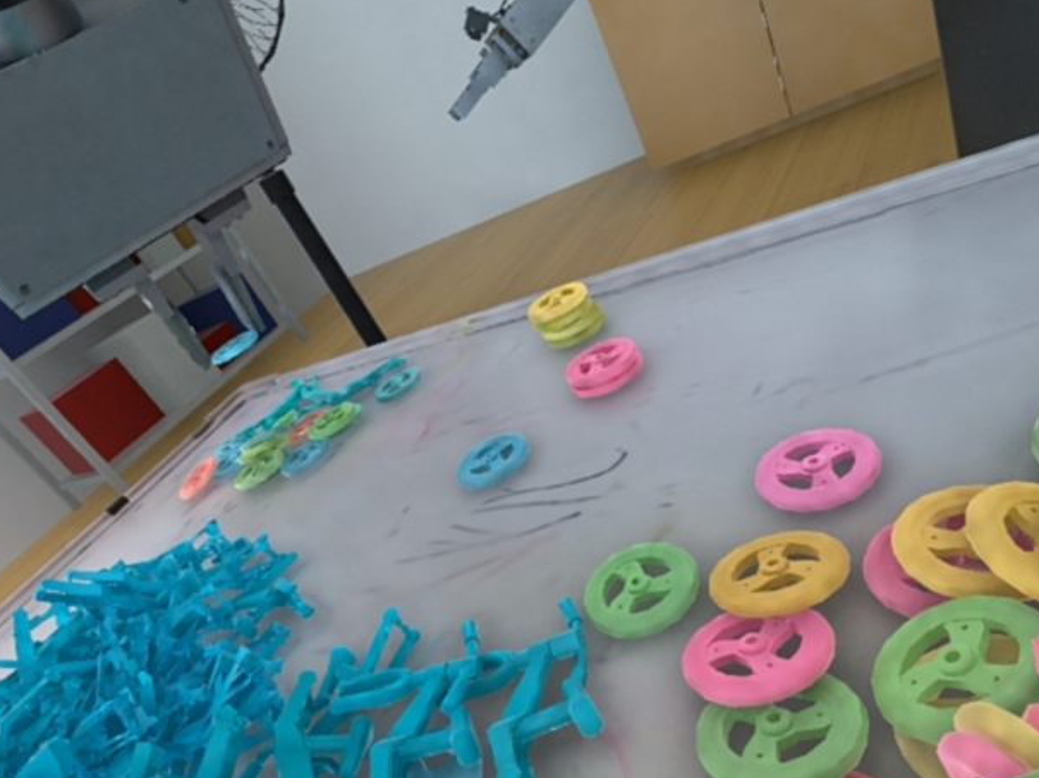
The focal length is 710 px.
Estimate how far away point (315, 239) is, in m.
1.49
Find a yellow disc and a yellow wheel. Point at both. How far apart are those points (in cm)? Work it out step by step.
Yellow disc: at (811, 586), depth ~ 14.5 cm
Yellow wheel: at (993, 507), depth ~ 12.7 cm
Gap across the image ~ 3.0 cm
Depth gap = 14.5 - 12.7 = 1.8 cm
Straight-line distance = sqrt(gap across the image**2 + depth gap**2) = sqrt(3.0**2 + 1.8**2) = 3.5 cm
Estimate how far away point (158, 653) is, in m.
0.23
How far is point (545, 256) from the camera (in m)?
2.26
